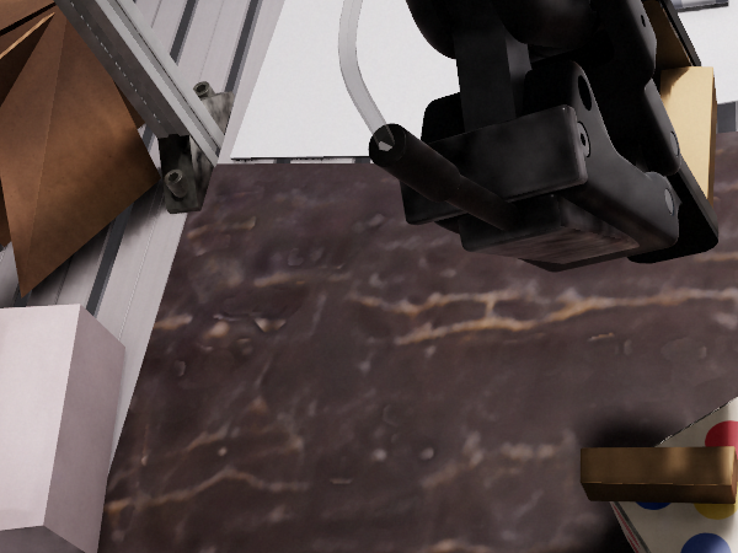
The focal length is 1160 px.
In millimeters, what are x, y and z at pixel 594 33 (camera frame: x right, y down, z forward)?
(42, -46, 215)

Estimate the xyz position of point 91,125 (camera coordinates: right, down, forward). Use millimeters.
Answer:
(-137, -75, 581)

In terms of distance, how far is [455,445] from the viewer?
0.458 metres

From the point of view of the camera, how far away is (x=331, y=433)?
482 mm

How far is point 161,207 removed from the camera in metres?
0.593

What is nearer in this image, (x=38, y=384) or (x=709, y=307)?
(x=709, y=307)

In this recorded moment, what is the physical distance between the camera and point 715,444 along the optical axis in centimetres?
36.1

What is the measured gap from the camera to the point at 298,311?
1.719ft

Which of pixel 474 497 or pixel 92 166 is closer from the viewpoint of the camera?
pixel 474 497

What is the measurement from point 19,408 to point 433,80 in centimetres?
24.7

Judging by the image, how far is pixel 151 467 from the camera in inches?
19.86

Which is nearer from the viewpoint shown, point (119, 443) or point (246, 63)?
point (119, 443)

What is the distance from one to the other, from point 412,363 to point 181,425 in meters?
0.107

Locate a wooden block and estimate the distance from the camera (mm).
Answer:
[616, 470], 351 mm

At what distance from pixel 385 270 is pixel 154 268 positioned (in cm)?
12.3

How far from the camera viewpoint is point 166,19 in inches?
26.73

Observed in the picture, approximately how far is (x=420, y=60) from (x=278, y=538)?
0.253m

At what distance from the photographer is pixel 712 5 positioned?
536 millimetres
